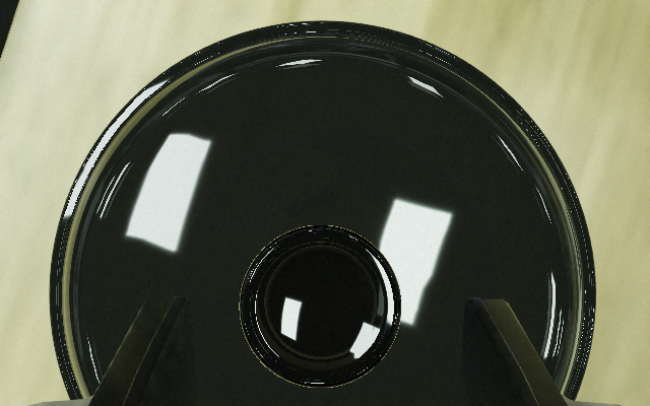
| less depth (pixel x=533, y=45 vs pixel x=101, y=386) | pixel x=101, y=386 |
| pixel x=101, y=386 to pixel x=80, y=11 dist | 18.8 cm |
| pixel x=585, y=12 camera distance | 23.9 cm |
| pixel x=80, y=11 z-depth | 24.0 cm |
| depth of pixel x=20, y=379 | 23.7 cm |
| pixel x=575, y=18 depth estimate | 23.9 cm |
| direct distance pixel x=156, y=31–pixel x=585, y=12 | 15.0 cm |
